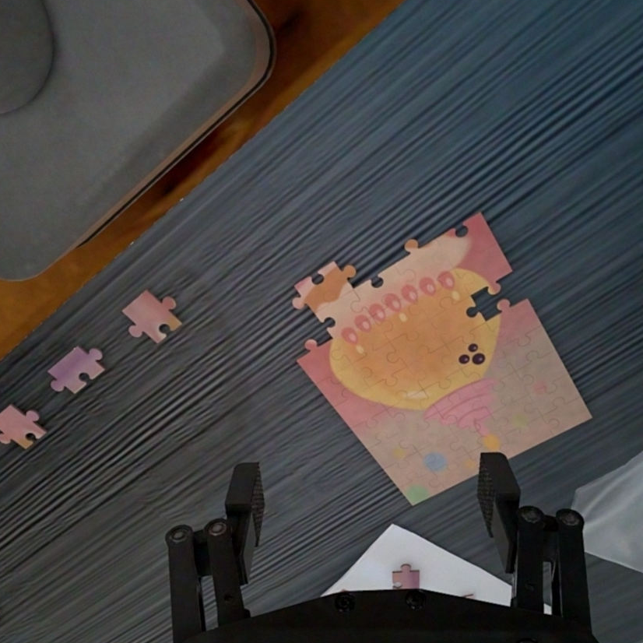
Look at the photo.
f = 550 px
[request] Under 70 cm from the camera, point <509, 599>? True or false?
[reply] true
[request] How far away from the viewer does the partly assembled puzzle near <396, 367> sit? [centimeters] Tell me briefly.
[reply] From the lens, the partly assembled puzzle near <396, 367> is about 25.6 cm away.
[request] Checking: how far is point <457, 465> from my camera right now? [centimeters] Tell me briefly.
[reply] The depth of point <457, 465> is 28.1 cm.
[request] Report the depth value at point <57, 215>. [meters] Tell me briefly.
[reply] Point <57, 215> is at a depth of 0.702 m.
